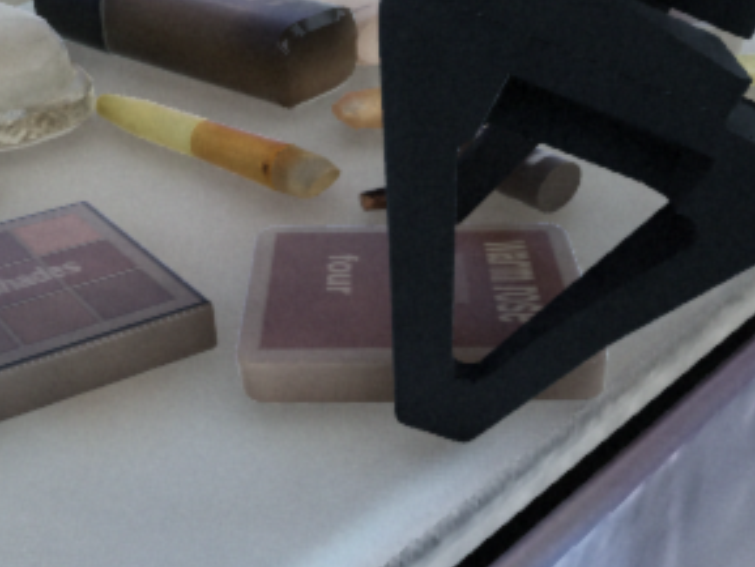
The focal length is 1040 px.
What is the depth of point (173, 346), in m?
0.21
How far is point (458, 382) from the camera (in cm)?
17.6
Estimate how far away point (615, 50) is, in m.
0.13
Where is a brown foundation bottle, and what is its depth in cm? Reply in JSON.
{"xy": [306, 37], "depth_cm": 31.3}
